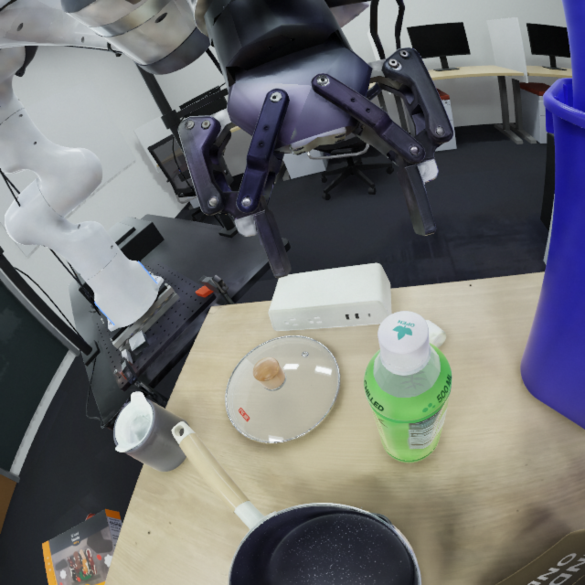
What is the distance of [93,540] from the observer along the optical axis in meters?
0.39

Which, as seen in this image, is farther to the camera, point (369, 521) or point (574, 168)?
point (369, 521)

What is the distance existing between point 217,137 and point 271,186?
4.3 centimetres

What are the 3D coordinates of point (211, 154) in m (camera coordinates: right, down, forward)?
(-0.049, -0.083, 0.160)

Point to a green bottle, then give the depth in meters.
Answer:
(405, 431), 0.194 meters

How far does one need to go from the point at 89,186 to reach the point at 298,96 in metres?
0.54

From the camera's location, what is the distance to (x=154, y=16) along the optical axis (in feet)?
0.45

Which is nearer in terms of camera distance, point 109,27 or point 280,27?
point 280,27

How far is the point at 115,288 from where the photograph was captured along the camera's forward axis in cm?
56.0

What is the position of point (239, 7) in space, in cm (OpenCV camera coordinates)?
(-2.6, -14.3, 9.7)

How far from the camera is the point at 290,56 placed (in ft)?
0.40

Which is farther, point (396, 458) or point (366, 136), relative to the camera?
point (396, 458)

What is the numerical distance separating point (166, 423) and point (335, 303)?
286mm

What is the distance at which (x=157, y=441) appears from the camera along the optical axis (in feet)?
1.07

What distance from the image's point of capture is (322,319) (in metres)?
0.43

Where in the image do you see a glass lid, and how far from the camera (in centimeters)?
[279,377], 35.8 centimeters

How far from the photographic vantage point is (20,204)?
38.3 centimetres

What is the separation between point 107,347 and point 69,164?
0.47 meters

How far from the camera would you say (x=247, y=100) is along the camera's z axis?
133 mm

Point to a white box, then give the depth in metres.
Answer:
(309, 310), 0.419 metres

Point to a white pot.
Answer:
[277, 559]
